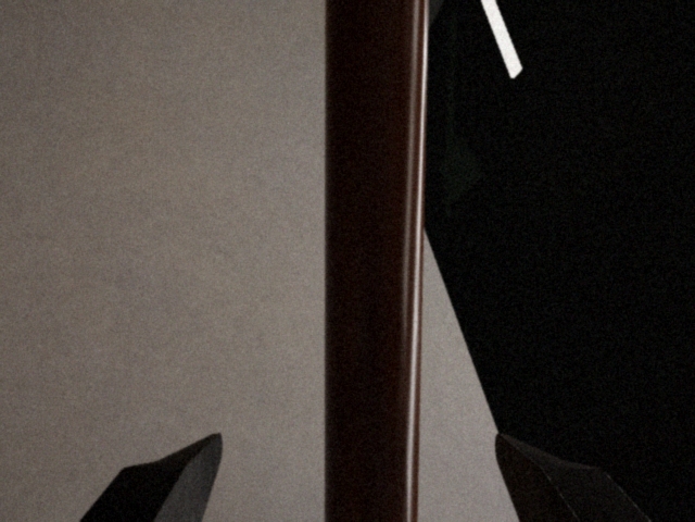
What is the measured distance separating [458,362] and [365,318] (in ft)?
4.286

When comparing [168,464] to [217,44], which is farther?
[217,44]

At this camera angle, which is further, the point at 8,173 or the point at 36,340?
the point at 8,173

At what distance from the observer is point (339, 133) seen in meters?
0.133

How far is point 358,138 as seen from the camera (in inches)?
5.14

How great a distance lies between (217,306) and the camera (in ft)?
4.104

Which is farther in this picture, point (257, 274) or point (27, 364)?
point (257, 274)

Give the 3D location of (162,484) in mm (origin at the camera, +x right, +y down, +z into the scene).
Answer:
(-35, 42, 107)

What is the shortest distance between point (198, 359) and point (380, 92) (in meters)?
1.119

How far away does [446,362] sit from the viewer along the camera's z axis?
4.529 feet

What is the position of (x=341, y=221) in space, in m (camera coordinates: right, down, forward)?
(-0.001, -0.009, 0.135)

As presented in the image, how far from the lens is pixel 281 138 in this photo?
156.9 centimetres

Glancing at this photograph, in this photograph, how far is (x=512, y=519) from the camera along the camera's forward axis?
4.044 feet

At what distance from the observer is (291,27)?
182.9 centimetres

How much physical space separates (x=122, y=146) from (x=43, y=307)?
17.70 inches

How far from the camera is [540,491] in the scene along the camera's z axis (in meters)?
0.113

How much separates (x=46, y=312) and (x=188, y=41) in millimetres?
902
